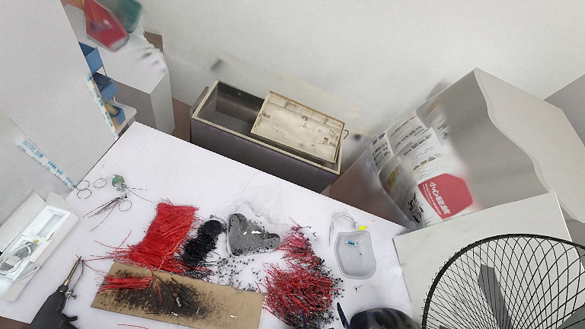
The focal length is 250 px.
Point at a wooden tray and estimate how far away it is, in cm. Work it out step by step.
Location: (289, 124)
Edges: (259, 112), (339, 141)
Apparent size = sqrt((339 - 259)^2 + (141 - 112)^2) = 85 px
Real size ≈ 43.1 cm
Depth = focal length * real size / apparent size = 250 * 43.1 / 85 = 126.8 cm
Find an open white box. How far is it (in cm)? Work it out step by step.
Location: (51, 231)
Edges: (2, 224), (46, 259)
Apparent size = sqrt((46 - 2)^2 + (259 - 224)^2) = 56 px
Real size ≈ 12.7 cm
Depth = focal length * real size / apparent size = 250 * 12.7 / 56 = 56.7 cm
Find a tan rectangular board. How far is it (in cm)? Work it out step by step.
Location: (228, 304)
Edges: (102, 283), (262, 317)
Apparent size = sqrt((262 - 102)^2 + (317 - 283)^2) = 164 px
Real size ≈ 41.9 cm
Depth = focal length * real size / apparent size = 250 * 41.9 / 164 = 63.9 cm
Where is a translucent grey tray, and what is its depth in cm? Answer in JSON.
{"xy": [348, 265], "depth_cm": 85.2}
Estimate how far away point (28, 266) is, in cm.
56.7
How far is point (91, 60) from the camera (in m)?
0.634
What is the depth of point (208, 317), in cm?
64.8
